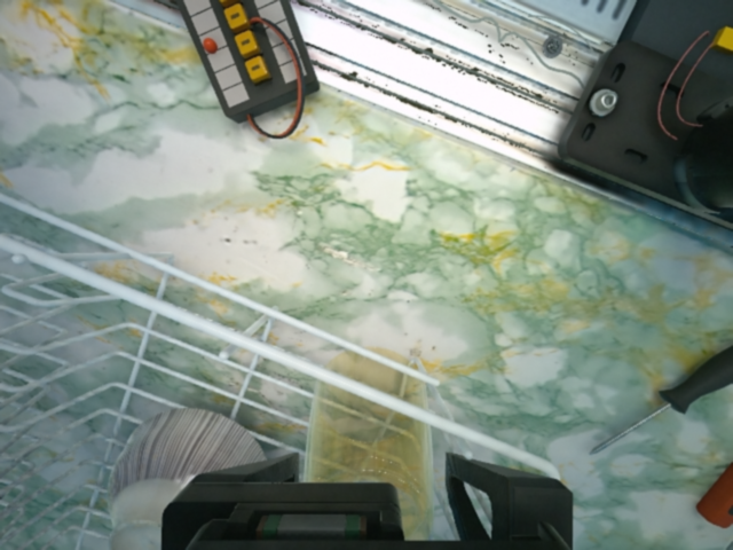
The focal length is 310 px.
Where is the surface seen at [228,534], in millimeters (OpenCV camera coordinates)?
(-37, 70, 85)

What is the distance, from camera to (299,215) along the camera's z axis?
0.230 m

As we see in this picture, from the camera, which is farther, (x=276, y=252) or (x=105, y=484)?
(x=105, y=484)

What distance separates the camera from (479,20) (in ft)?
0.652

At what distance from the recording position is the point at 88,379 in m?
0.264

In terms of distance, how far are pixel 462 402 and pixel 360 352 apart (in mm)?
133

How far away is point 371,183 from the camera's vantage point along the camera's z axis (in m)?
0.225

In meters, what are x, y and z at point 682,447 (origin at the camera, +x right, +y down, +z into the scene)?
(0.275, 0.150, 0.272)

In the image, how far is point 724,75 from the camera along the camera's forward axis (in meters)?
0.191

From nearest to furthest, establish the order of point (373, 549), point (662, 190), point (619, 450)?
point (373, 549)
point (662, 190)
point (619, 450)

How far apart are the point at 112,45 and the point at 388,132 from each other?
0.191m

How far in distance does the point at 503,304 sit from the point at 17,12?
0.387 m

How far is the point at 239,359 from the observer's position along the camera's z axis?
25.8cm

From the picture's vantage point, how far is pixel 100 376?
263mm

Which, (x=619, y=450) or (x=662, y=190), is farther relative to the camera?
(x=619, y=450)

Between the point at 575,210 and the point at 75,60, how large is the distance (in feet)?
1.182

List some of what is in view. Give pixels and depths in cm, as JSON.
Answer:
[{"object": "white wire dish rack", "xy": [78, 272], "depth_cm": 12.0}, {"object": "black handled screwdriver", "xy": [675, 398], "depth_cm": 24.4}, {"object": "black box", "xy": [244, 79], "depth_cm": 19.3}]

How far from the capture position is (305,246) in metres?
0.236
